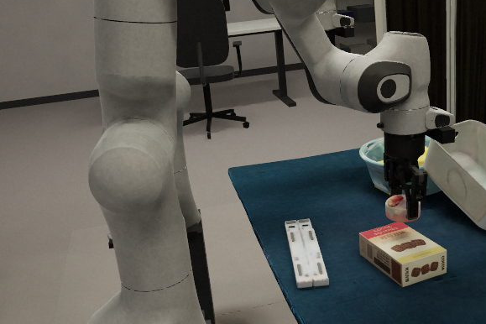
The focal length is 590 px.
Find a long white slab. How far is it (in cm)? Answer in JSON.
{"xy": [313, 265], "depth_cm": 114.3}
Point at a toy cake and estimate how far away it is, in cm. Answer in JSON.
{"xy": [399, 209], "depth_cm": 110.6}
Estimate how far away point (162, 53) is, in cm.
77.0
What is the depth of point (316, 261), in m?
1.16
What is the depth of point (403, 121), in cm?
103.9
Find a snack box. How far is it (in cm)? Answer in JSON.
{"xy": [418, 258], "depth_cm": 106.7}
